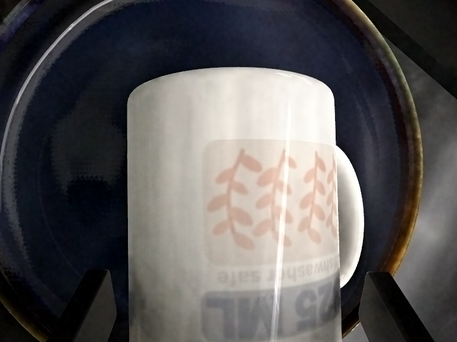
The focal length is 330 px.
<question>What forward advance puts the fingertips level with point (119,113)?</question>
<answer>68 millimetres</answer>
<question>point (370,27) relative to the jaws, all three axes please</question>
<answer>70 millimetres right / 85 millimetres up / 85 millimetres forward</answer>
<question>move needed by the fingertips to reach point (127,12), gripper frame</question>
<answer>57 millimetres left / 92 millimetres up / 91 millimetres forward</answer>
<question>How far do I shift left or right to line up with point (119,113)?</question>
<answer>60 millimetres left</answer>
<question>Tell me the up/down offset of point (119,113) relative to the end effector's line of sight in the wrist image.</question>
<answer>43 millimetres up</answer>
